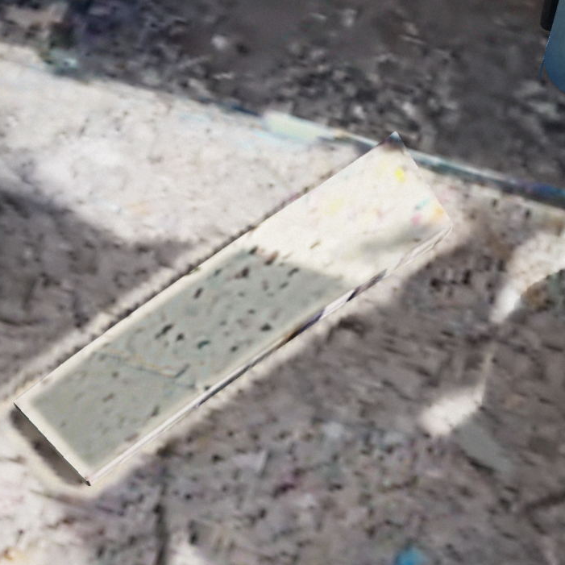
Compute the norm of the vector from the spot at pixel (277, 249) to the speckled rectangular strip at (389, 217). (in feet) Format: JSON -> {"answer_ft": 0.4}
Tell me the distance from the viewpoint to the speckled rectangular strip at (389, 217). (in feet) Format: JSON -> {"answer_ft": 4.6}
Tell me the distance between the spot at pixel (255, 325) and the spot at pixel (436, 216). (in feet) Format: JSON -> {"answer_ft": 0.7}
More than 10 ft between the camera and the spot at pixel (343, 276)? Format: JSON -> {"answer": false}
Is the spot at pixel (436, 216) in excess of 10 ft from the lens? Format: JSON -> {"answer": false}
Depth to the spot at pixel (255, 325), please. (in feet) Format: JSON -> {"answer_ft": 4.5}
